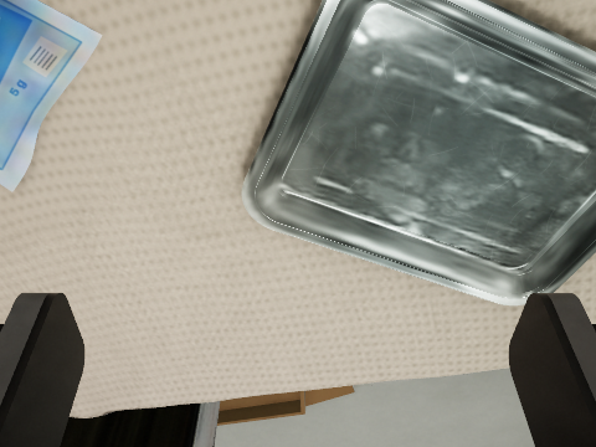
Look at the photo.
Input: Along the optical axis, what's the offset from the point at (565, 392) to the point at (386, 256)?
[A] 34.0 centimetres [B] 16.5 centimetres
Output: [A] 34.0 centimetres
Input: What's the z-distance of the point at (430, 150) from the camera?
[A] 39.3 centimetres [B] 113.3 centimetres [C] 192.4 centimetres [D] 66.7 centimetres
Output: [A] 39.3 centimetres
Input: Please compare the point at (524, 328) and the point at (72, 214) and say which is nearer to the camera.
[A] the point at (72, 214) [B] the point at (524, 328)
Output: [B] the point at (524, 328)
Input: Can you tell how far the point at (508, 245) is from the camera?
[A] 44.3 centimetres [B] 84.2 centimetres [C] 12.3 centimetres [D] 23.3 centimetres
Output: [A] 44.3 centimetres
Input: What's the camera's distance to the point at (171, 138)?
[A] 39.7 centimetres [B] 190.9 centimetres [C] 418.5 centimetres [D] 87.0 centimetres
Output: [A] 39.7 centimetres
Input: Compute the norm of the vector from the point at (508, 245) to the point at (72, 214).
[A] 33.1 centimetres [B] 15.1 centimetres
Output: [A] 33.1 centimetres
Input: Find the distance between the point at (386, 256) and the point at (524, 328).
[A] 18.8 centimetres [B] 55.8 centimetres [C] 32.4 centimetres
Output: [C] 32.4 centimetres
